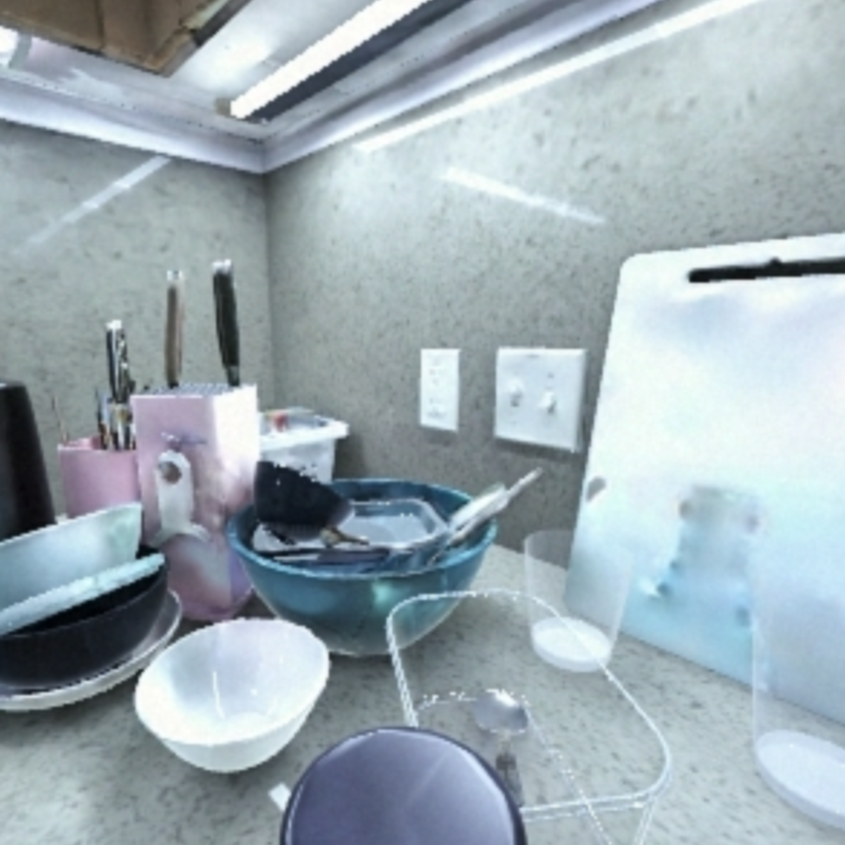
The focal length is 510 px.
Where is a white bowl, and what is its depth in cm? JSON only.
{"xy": [237, 687], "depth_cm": 40.0}
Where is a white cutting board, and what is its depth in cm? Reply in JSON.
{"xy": [757, 451], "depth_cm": 42.6}
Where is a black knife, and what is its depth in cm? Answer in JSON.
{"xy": [226, 286], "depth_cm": 52.0}
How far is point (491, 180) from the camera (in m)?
0.622
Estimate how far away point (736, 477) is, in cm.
43.5
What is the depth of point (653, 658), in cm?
45.7
